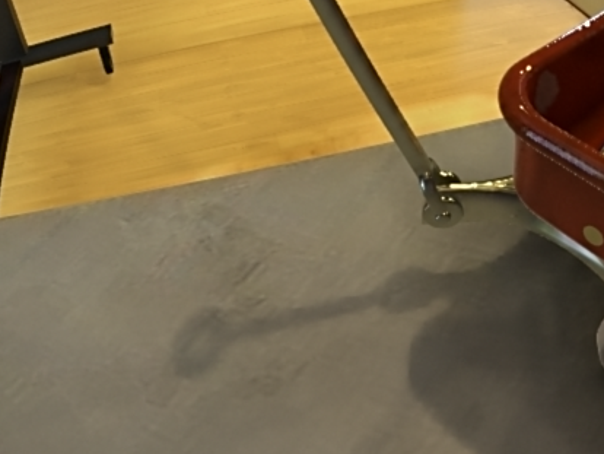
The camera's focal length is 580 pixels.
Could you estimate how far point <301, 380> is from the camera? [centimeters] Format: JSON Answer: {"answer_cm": 9.0}
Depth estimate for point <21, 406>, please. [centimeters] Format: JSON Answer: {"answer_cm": 9.0}
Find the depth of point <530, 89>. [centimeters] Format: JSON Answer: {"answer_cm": 6.8}
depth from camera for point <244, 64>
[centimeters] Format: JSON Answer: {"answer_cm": 154.3}
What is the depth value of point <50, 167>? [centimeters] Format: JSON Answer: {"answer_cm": 132.7}
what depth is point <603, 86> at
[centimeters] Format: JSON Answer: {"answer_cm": 8.2}
